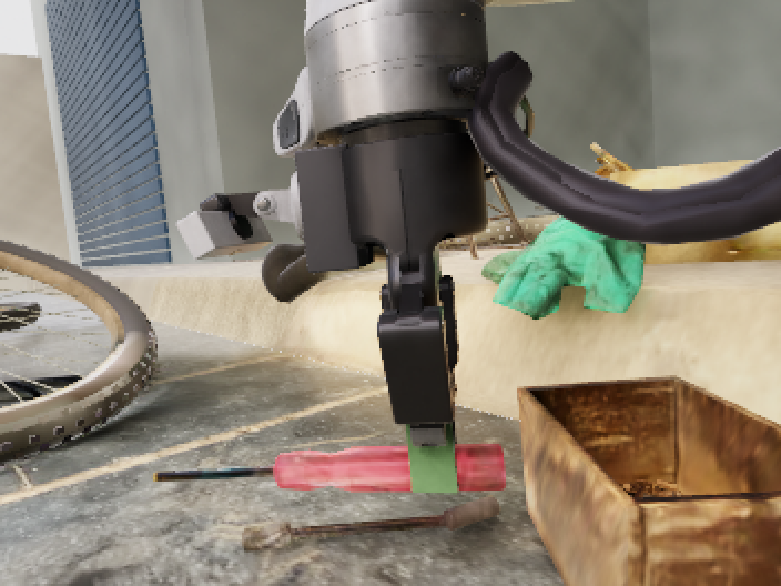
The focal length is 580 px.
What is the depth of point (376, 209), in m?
0.265
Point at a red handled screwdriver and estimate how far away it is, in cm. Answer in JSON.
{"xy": [362, 462], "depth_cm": 30.9}
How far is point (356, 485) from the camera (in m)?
0.309
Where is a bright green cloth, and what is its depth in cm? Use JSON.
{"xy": [538, 280], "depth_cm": 56.1}
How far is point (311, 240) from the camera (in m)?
0.284
